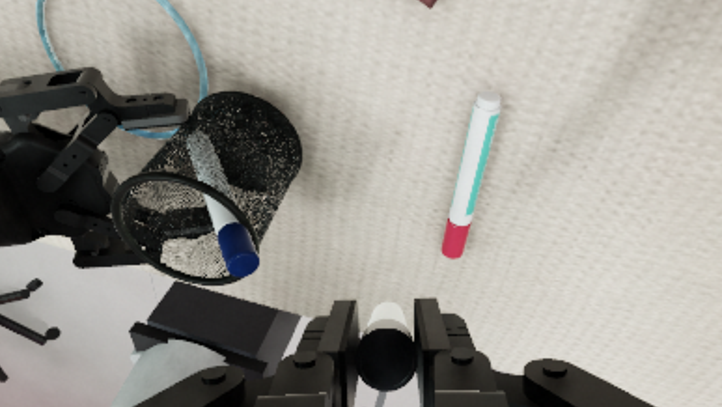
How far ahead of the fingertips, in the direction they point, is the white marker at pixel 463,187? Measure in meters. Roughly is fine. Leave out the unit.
0.21

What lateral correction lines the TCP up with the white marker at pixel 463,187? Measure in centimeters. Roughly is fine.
right 5

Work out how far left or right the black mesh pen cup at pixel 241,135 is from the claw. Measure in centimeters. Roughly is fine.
left 9

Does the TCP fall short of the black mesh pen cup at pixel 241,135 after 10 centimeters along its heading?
yes

